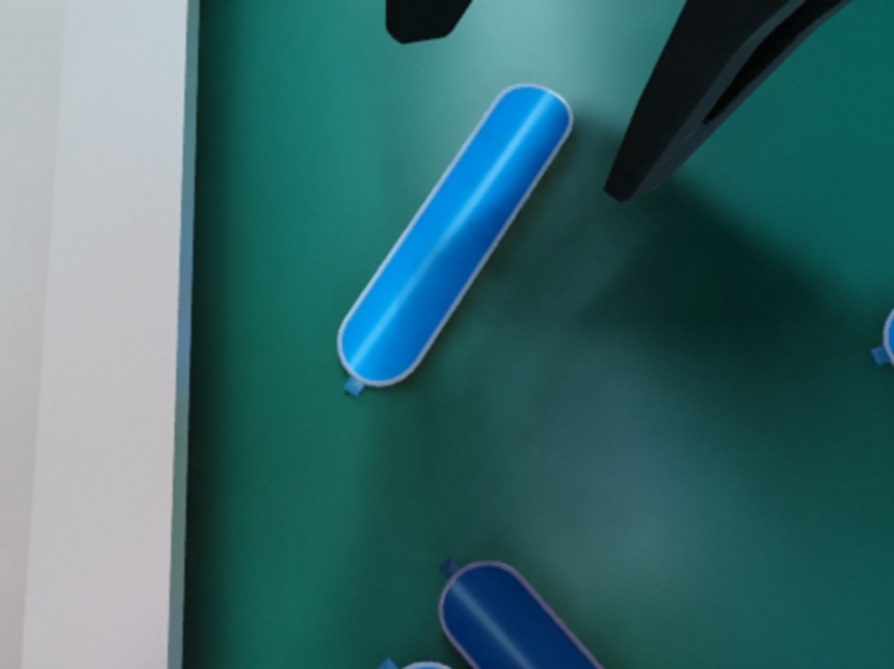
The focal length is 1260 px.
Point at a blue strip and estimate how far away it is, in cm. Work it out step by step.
Pixel: (478, 180)
Opposite edges: (347, 392), (550, 88)
Size in pixels = sqrt((550 - 347)**2 + (392 - 88)**2) = 366 px
Physical size ~ 6.4 cm
Distance = focal length * physical size / size in pixels = 1260 * 6.4 / 366 = 22.0 cm
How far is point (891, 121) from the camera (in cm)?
22.1
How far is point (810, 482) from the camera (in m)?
0.199
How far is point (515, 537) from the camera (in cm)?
19.5
